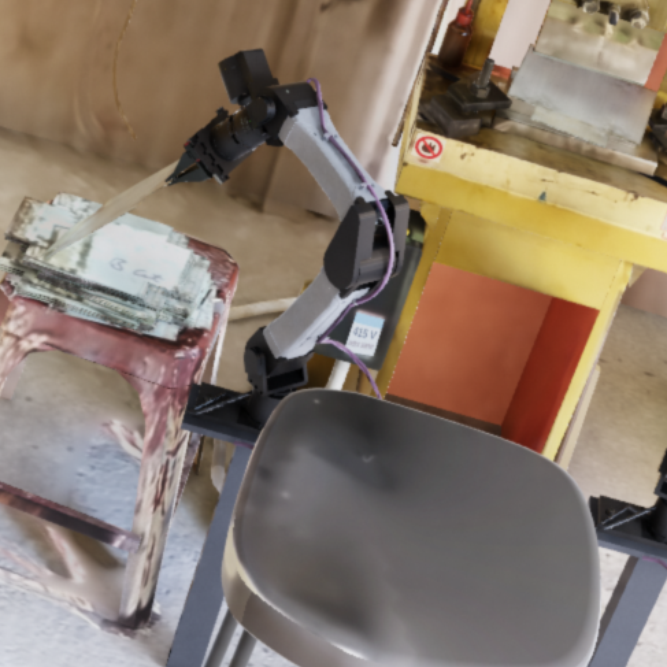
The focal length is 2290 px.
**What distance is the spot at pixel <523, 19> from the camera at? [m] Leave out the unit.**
4.48

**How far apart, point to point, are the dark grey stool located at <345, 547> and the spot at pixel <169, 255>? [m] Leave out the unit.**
0.88

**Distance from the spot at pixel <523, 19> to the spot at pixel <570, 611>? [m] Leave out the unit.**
1.90

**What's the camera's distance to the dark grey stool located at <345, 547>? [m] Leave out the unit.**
2.82

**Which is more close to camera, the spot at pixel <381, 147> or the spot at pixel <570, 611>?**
spot at pixel <570, 611>

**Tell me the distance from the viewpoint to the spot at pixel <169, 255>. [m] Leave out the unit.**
3.57

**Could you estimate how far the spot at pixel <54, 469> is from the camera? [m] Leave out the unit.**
3.93

